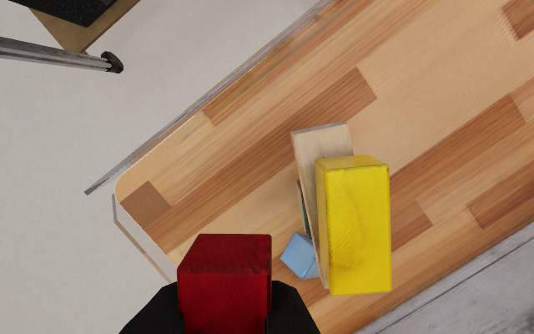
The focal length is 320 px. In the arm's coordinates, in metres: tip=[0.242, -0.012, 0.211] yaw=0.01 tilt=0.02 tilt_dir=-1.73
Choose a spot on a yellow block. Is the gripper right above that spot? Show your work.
Yellow block: pixel (353, 190)
Where the gripper would land: (252, 188)
Offset right in the picture ≈ 0.051 m
Offset up in the picture ≈ 0.037 m
Picture right, in the arm's axes = (cos(yaw), sin(yaw)) = (cos(0.01), sin(0.01)) = (1.000, 0.010)
Picture up, in the arm's axes = (-sin(yaw), cos(yaw)) = (-0.010, 1.000)
Move = offset right * picture right + offset up * picture up = 0.051 * (1.000, 0.010) + 0.037 * (-0.010, 1.000) = (0.051, 0.038) m
Target = tip + move = (0.242, -0.012) + (0.051, 0.038) = (0.293, 0.026) m
Distance to move = sqrt(0.051^2 + 0.038^2) = 0.064 m
Lined up (within 0.02 m)? 0.064 >= 0.02, so no
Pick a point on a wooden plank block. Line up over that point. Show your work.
Wooden plank block: pixel (316, 143)
Where the gripper would land: (252, 188)
Offset right in the picture ≈ 0.040 m
Offset up in the picture ≈ 0.054 m
Picture right, in the arm's axes = (cos(yaw), sin(yaw)) = (cos(0.01), sin(0.01)) = (1.000, 0.010)
Picture up, in the arm's axes = (-sin(yaw), cos(yaw)) = (-0.010, 1.000)
Move = offset right * picture right + offset up * picture up = 0.040 * (1.000, 0.010) + 0.054 * (-0.010, 1.000) = (0.039, 0.054) m
Target = tip + move = (0.242, -0.012) + (0.039, 0.054) = (0.281, 0.042) m
Distance to move = sqrt(0.039^2 + 0.054^2) = 0.067 m
Lined up to begin with (within 0.02 m)? 0.067 >= 0.02, so no
